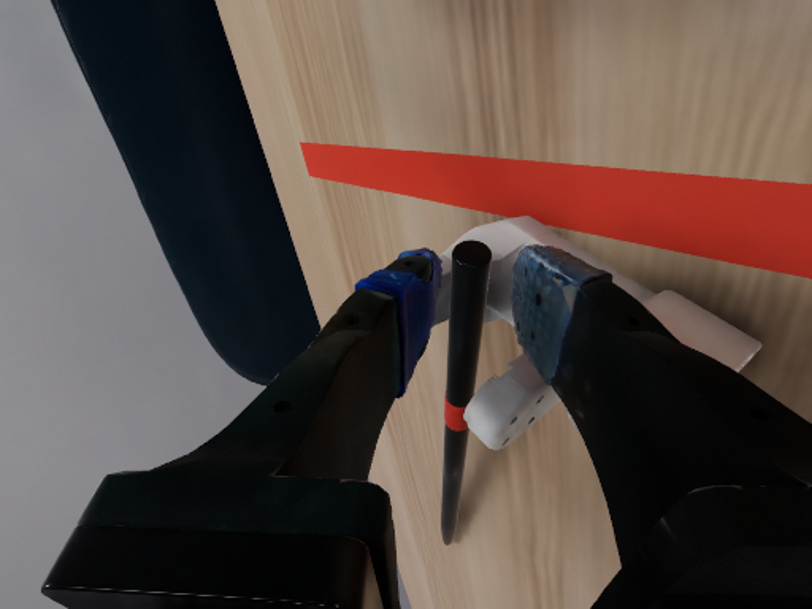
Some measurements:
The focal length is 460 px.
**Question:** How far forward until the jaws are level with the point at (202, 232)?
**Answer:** 22.7 cm

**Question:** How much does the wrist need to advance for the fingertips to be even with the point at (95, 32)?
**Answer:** 25.6 cm

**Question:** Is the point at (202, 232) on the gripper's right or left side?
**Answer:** left

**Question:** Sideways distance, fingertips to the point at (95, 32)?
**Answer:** 25.1 cm to the left

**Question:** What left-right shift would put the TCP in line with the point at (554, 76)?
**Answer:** 2.0 cm to the right

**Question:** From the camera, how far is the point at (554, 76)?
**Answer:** 12.4 cm

